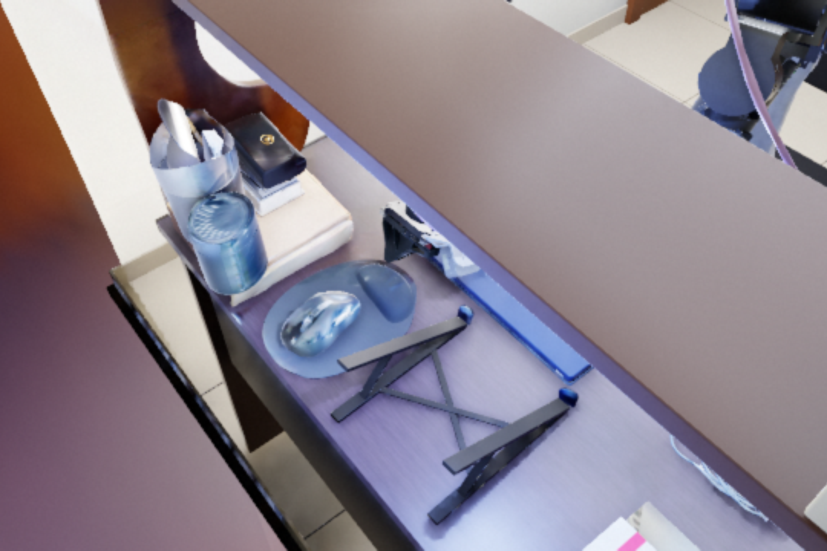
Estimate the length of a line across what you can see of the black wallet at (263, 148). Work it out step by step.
Real size ≈ 7.3 cm
Edges: (245, 165), (280, 133)
Apparent size = sqrt((280 - 245)^2 + (165 - 133)^2) = 47 px
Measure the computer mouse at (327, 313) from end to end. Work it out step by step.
Real size ≈ 11.5 cm
Edges: (291, 350), (347, 293)
Apparent size = sqrt((347 - 291)^2 + (350 - 293)^2) = 80 px
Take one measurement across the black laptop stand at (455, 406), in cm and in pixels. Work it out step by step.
Real size ≈ 21.0 cm
Edges: (391, 339), (509, 463)
Apparent size = sqrt((509 - 391)^2 + (463 - 339)^2) = 171 px
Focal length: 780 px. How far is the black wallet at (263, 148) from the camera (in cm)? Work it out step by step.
Depth = focal length * real size / apparent size = 780 * 7.3 / 47 = 121.1 cm
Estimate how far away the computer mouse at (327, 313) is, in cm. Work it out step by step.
Depth = focal length * real size / apparent size = 780 * 11.5 / 80 = 112.1 cm
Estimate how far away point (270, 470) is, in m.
1.787
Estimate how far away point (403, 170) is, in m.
0.556
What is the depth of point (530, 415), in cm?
95.7
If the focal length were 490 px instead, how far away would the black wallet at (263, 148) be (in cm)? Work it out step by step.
Depth = focal length * real size / apparent size = 490 * 7.3 / 47 = 76.1 cm
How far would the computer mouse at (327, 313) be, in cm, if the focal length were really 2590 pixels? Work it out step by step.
Depth = focal length * real size / apparent size = 2590 * 11.5 / 80 = 372.3 cm
